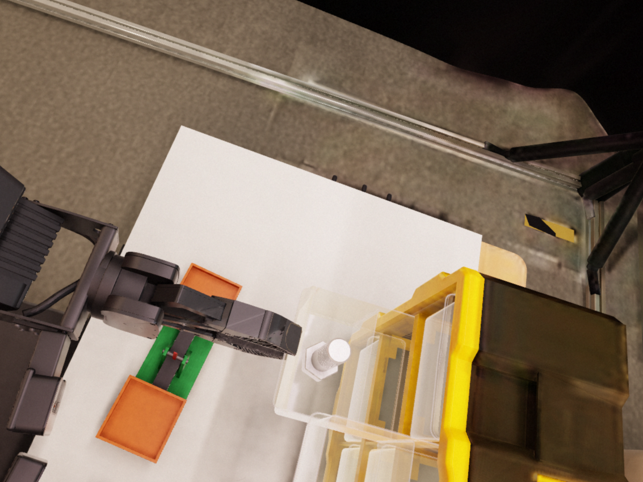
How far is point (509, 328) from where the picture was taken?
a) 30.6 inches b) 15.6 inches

b)

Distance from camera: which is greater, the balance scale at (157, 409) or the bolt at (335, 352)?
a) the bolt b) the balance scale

b)

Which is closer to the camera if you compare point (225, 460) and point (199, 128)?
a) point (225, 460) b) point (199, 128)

a)

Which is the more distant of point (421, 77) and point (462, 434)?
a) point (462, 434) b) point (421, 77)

b)

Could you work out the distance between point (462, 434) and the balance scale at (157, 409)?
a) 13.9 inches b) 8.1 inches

a)

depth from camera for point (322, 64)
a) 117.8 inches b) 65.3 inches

b)

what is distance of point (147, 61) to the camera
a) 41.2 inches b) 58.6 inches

b)

